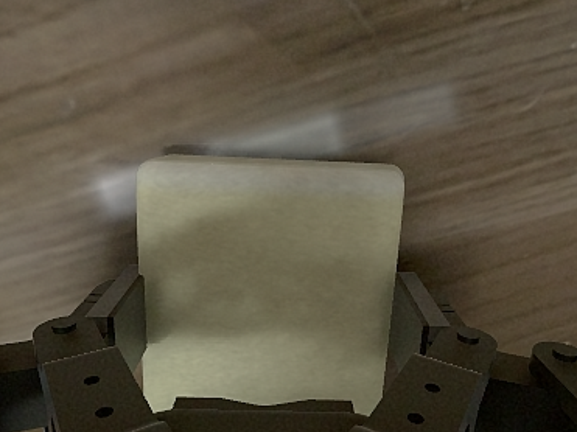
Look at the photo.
Depth of the point at (210, 25) from the viewer?
Answer: 5.3 inches
What's the distance from my viewpoint to the point at (198, 386)?
Answer: 5.7 inches
How far off is the point at (257, 324) from whoever took this picture?
Answer: 5.5 inches
I'd like the distance from the camera to the point at (190, 367).
Answer: 5.7 inches
